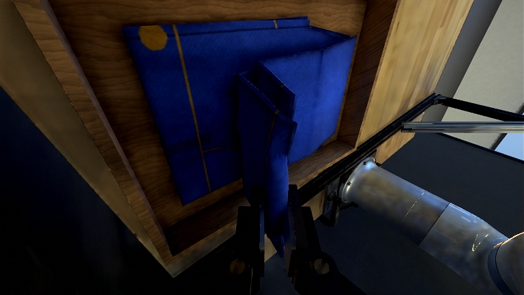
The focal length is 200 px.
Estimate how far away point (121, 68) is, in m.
0.133
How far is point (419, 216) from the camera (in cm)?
35.0
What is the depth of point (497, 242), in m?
0.314
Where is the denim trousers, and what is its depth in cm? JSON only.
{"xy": [263, 126], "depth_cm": 12.4}
